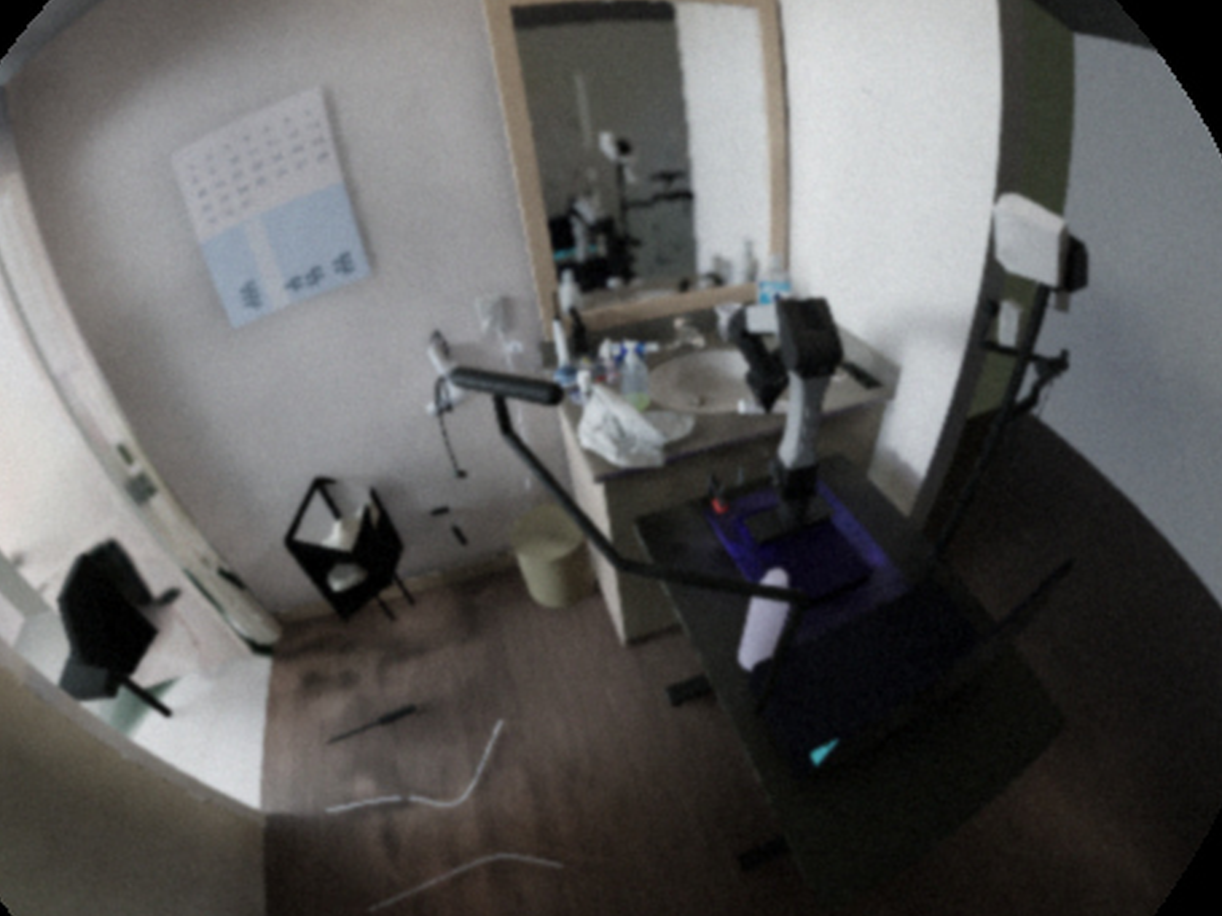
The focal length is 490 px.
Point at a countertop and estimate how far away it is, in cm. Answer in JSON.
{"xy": [705, 433], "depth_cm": 114.2}
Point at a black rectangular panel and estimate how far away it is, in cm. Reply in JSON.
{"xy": [893, 678], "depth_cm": 66.1}
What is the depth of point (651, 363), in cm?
142.8
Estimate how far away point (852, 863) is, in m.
0.51
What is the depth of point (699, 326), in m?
1.54
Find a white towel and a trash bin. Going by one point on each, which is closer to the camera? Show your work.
White towel: at (611, 415), depth ≈ 109.9 cm
Trash bin: at (557, 549), depth ≈ 167.2 cm
Compare the depths: 109.9 < 167.2
Closer: white towel
